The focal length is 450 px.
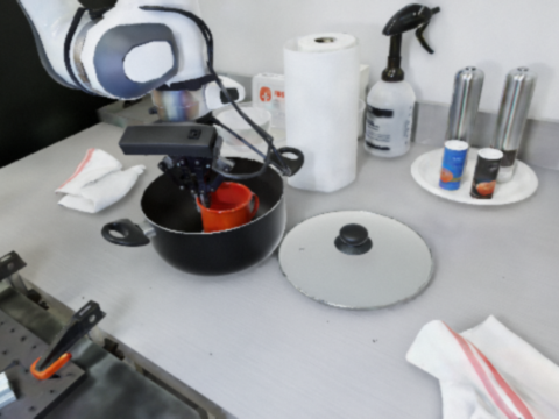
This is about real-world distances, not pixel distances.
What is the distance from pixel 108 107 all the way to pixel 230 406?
106.3cm

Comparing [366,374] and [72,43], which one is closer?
[72,43]

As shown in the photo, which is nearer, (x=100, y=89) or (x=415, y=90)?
(x=100, y=89)

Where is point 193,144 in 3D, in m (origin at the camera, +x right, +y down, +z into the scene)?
(-0.109, -0.082, 0.569)

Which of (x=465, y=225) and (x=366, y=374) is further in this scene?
(x=465, y=225)

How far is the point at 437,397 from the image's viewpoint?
1.782 feet

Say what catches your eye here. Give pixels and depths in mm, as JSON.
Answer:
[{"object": "spray bottle", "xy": [391, 122], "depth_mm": 983}, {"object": "red striped white towel", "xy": [90, 192], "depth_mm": 917}, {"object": "white paper towel roll", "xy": [335, 82], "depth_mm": 804}, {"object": "glass lid", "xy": [352, 241], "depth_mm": 708}, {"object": "dark shaker can", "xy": [483, 167], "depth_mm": 834}]

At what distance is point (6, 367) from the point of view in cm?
53.7

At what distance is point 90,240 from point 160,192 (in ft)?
0.541

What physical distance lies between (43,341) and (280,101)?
797 mm

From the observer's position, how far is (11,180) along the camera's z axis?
3.436 ft

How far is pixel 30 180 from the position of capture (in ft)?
3.418

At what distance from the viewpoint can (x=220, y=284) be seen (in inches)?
28.28

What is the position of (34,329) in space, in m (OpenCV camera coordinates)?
(-0.335, 0.165, 0.600)

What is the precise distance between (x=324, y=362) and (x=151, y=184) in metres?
0.425

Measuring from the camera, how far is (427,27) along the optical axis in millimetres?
965

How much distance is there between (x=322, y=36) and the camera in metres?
0.862

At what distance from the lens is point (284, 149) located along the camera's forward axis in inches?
33.69
